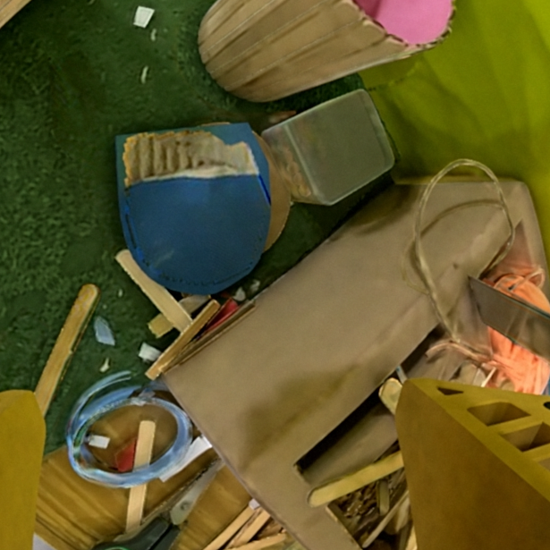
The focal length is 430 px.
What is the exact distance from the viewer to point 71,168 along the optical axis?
6.87 inches

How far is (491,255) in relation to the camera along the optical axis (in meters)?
0.18

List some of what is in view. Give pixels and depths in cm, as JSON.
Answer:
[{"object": "light blue ribbon coil", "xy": [156, 469], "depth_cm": 22.0}, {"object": "green black scissors", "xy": [152, 535], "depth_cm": 22.1}, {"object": "round stick holder", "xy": [289, 17], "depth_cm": 12.9}]

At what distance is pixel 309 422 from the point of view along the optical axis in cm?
14.5

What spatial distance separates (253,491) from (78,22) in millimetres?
213

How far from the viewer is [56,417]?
0.19 metres

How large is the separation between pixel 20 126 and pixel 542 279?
10.67 inches

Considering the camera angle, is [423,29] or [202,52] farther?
[202,52]

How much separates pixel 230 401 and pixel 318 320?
0.169ft

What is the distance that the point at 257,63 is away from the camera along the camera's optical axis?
162 mm

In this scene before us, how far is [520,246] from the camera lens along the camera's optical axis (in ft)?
0.68

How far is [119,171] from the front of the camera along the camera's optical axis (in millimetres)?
180

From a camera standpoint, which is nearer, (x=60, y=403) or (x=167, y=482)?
(x=60, y=403)

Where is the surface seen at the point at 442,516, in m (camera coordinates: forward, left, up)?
(0.073, -0.034, -0.048)

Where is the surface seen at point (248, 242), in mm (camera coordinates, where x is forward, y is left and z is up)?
(216, 13, 16)

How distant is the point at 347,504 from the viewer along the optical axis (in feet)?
0.59

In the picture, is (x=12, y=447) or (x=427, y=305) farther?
(x=427, y=305)

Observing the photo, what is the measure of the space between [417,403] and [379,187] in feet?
0.66
